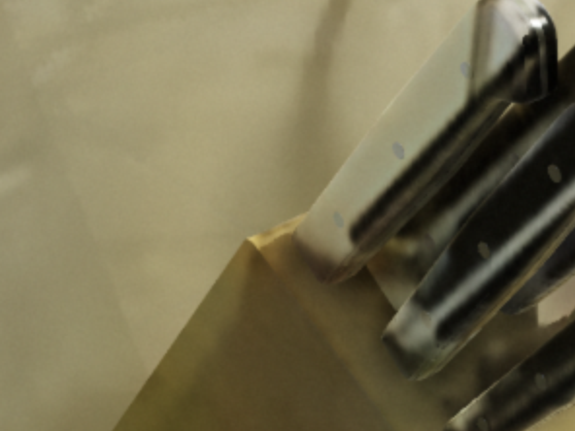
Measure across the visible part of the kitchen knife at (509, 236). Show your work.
Physical size ≈ 2.1 cm
Edges: (478, 205), (539, 266)
Size in the image = √((539 − 478)² + (266 − 205)²) = 86 px
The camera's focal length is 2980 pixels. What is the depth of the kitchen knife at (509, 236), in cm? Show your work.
Distance = focal length × physical size ÷ size in the image = 2980 × 2.1 ÷ 86 = 72.8 cm
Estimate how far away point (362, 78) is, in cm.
97.9
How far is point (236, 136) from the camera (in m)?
0.95
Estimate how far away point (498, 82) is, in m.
0.69
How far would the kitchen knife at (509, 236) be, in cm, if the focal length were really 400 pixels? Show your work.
Distance = focal length × physical size ÷ size in the image = 400 × 2.1 ÷ 86 = 9.8 cm
